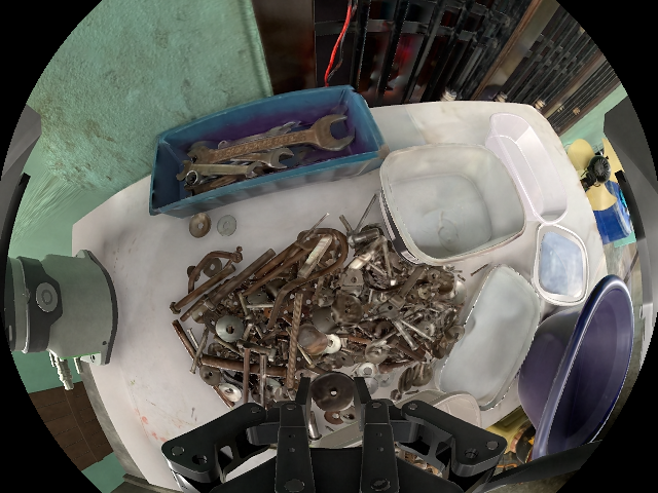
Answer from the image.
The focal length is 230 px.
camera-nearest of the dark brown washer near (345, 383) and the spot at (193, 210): dark brown washer near (345, 383)
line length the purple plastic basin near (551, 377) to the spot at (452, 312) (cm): 17.0
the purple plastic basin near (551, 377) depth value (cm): 15.1
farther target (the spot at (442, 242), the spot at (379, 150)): spot at (442, 242)
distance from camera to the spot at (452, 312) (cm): 26.0
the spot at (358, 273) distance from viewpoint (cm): 25.7
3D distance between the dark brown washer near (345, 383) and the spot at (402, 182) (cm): 24.8
